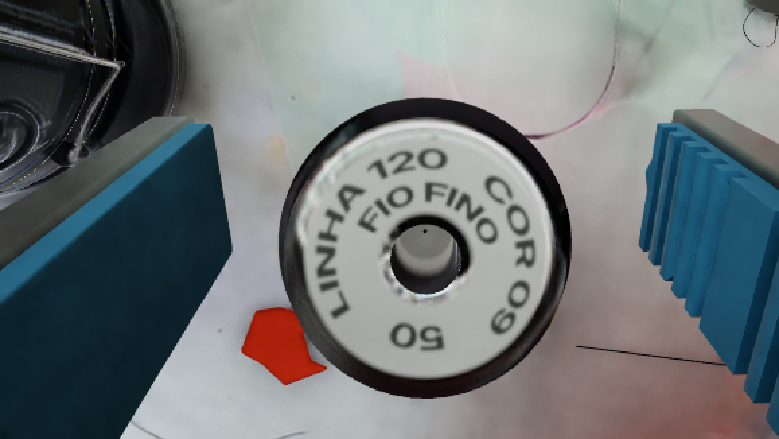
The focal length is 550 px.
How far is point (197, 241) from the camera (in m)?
0.07
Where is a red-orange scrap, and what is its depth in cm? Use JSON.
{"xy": [269, 342], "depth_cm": 17.2}
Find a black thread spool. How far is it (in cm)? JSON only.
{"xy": [396, 274], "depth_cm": 6.3}
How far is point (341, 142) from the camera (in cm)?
6.7
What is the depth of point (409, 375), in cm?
6.2
